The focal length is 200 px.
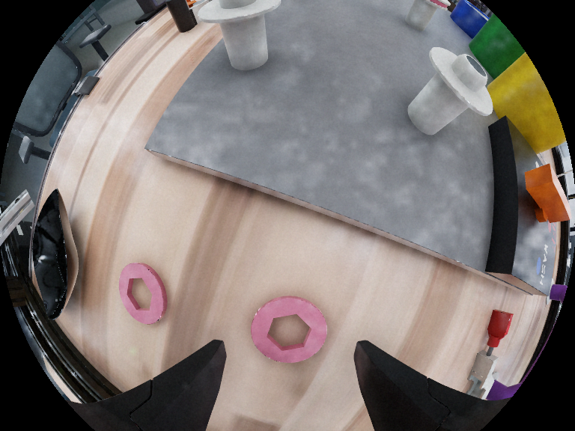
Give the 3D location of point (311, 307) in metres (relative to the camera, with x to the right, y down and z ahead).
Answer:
(0.011, 0.043, 0.086)

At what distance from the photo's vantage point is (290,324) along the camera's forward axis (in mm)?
89

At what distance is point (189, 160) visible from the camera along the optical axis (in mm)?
84

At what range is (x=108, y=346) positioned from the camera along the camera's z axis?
8.3 centimetres

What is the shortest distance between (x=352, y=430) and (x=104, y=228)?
0.226 m

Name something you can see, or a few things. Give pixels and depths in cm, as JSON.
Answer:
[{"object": "black shallow dish", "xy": [70, 269], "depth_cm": 7.2}, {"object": "grey rectangular board", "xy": [460, 159], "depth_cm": 8.6}, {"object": "gasket", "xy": [311, 345], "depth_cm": 8.3}]

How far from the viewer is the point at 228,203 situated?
0.097 m

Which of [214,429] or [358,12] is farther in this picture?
[358,12]

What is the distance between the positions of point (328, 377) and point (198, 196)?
0.406ft

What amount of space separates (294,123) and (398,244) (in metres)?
0.082

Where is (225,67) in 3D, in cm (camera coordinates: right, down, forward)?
(-3.7, -8.8, 9.2)

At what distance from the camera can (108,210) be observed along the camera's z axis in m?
0.096

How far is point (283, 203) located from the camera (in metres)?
0.097

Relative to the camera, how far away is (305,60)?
0.304ft

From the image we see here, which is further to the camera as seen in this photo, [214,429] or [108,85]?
[108,85]

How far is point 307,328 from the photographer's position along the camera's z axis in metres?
0.089

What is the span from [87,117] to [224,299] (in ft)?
0.714
